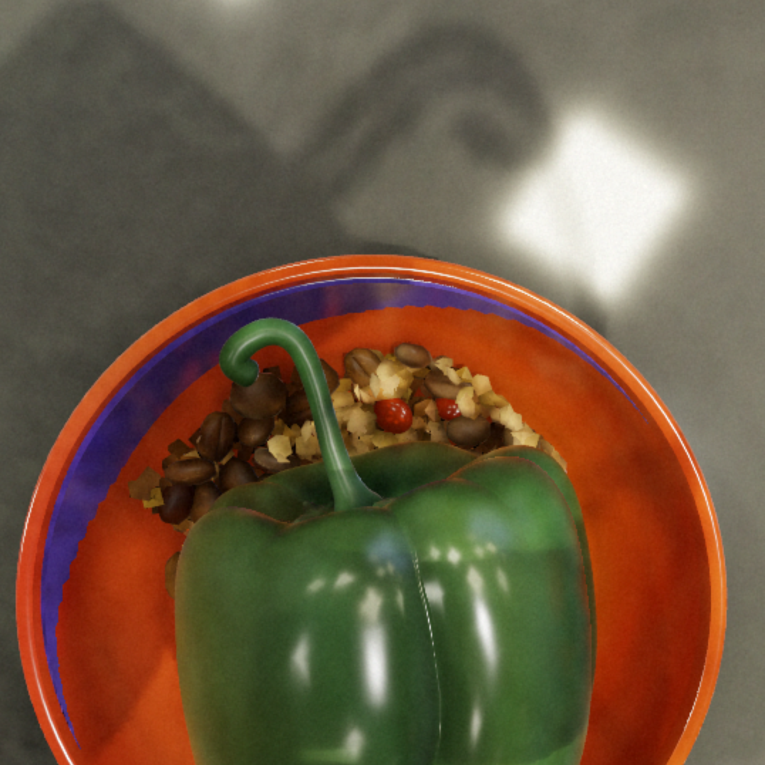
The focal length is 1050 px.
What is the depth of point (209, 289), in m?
0.24
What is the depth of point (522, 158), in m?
0.24
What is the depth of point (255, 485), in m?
0.21
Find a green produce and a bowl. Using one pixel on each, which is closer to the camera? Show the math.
Green produce: at (432, 570), depth: about 16.4 cm
Bowl: at (63, 533), depth: about 20.9 cm
Compare the depths: 16.4 < 20.9
Closer to the camera: green produce
